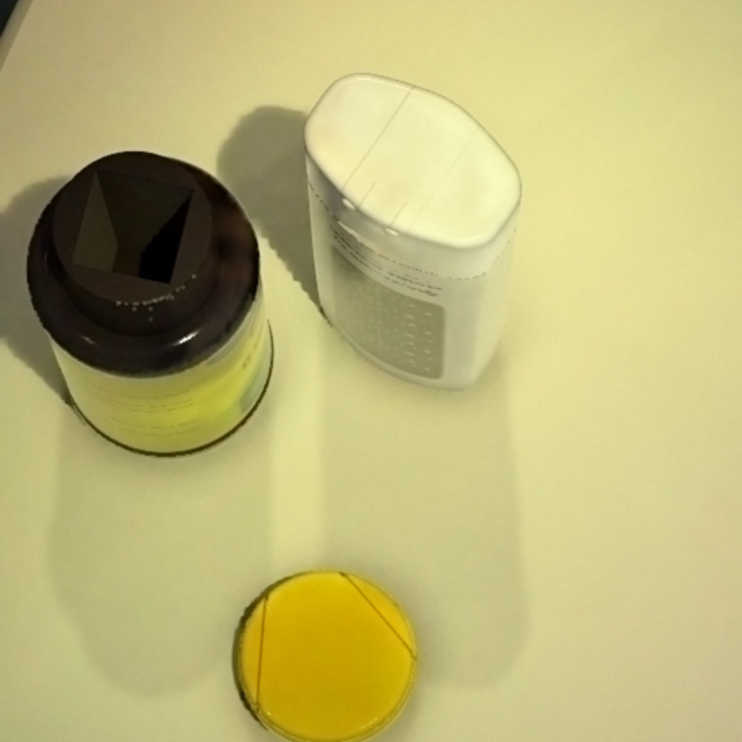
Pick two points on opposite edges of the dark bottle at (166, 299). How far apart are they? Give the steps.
True span ≈ 4.8 cm
Endpoints: (51, 346), (260, 261)
Span in pixels = √((260 − 51)² + (346 − 261)²) = 226 px
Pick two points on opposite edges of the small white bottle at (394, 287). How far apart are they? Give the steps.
True span ≈ 4.5 cm
Endpoints: (315, 267), (505, 317)
Span in pixels = √((505 − 315)² + (317 − 267)²) = 196 px
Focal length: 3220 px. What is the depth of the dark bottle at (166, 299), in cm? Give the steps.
Depth = focal length × true span / span in pixels = 3220 × 4.8 / 226 = 68.4 cm
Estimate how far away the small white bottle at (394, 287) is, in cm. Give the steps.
Depth = focal length × true span / span in pixels = 3220 × 4.5 / 196 = 73.9 cm
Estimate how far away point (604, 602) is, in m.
0.753
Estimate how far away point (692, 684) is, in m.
0.748
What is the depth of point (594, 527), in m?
0.758
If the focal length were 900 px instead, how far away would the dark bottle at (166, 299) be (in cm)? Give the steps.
Depth = focal length × true span / span in pixels = 900 × 4.8 / 226 = 19.1 cm
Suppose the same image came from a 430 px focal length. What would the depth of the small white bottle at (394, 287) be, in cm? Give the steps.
Depth = focal length × true span / span in pixels = 430 × 4.5 / 196 = 9.9 cm
